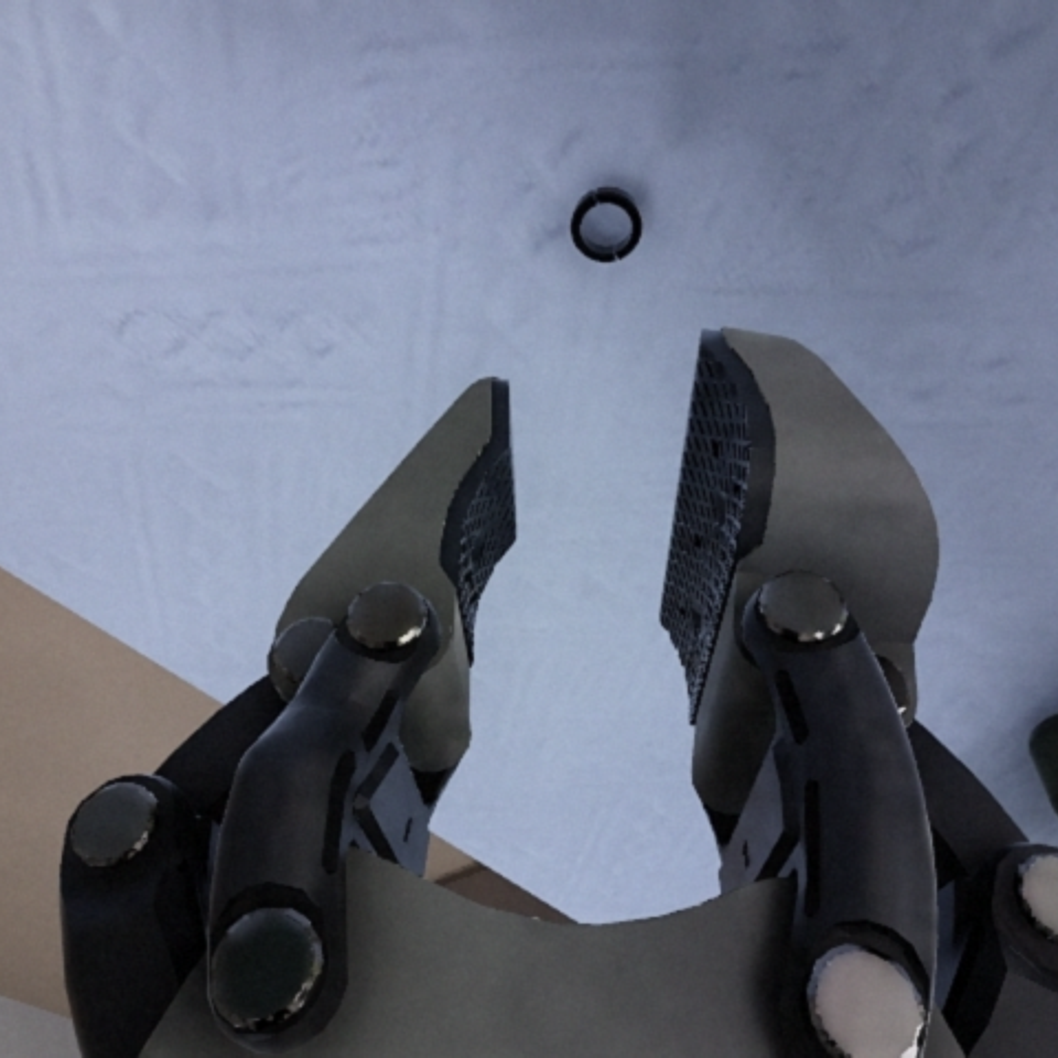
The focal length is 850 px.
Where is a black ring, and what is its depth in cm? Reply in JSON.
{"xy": [587, 201], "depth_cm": 15.5}
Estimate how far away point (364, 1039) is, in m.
0.064
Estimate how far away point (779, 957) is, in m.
0.067
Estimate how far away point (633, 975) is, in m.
0.066
